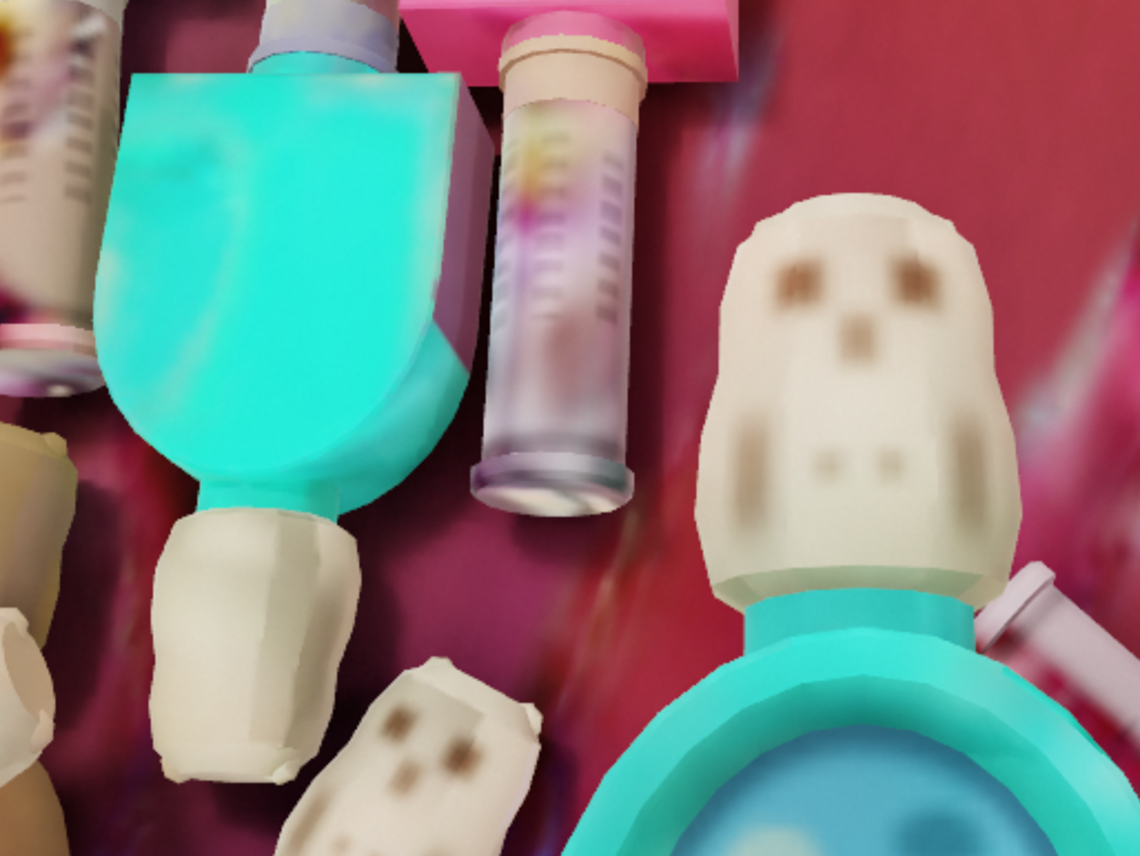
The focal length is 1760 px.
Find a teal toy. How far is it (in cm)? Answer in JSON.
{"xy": [349, 340], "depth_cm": 24.6}
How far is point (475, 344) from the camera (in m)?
0.27
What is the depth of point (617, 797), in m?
0.13
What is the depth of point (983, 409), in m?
0.14
